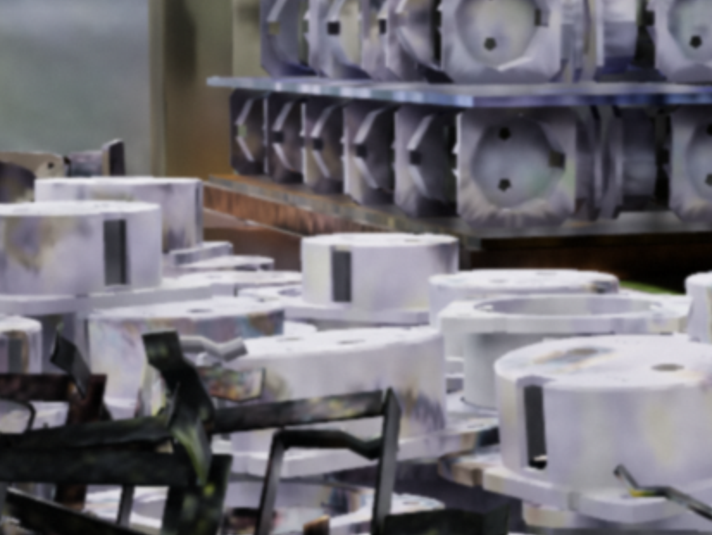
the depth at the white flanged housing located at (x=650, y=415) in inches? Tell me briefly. Approximately 15.5 inches.
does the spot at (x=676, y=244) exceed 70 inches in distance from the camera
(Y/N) N
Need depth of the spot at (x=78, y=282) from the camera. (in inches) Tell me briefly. Its depth is about 20.0 inches.
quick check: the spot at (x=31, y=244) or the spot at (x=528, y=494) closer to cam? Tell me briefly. The spot at (x=528, y=494), I think.
